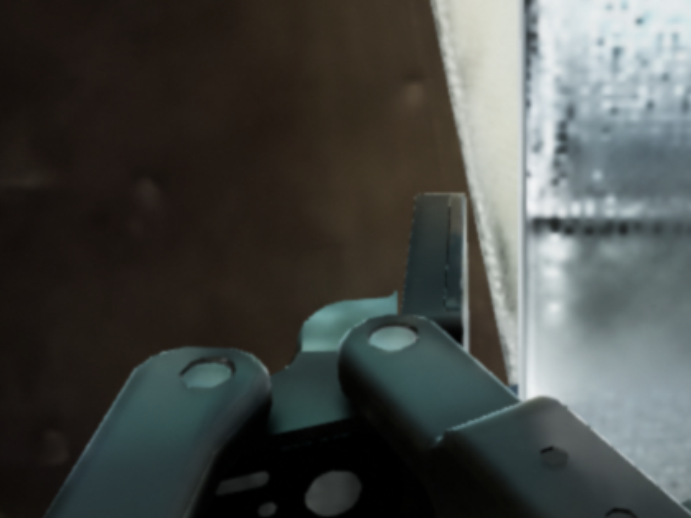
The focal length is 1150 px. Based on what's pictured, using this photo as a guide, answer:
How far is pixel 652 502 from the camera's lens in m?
0.086

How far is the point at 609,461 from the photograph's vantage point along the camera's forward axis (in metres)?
0.091

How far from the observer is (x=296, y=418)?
0.383 ft

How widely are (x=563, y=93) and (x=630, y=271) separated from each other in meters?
0.034

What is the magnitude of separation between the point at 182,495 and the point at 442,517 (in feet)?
0.074

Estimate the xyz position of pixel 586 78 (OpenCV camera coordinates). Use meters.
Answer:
(0.037, -0.028, 0.174)

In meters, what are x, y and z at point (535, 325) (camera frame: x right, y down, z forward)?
(0.033, 0.011, 0.195)

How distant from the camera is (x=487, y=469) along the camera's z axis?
92 millimetres

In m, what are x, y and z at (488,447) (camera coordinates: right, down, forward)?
(0.012, 0.016, 0.094)

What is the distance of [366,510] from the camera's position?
0.120 meters

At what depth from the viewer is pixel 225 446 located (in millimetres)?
108

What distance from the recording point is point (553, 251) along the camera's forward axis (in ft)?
0.618

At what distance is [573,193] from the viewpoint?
0.602 ft

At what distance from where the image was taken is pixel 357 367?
0.115 metres
